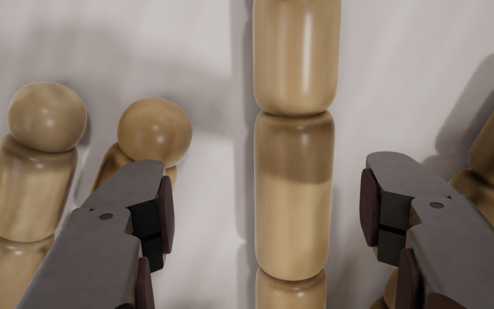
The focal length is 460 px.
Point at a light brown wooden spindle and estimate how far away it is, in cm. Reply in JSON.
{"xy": [282, 188], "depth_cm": 25.8}
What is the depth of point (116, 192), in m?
0.189
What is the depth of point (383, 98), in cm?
28.3
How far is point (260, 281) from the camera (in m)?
0.296
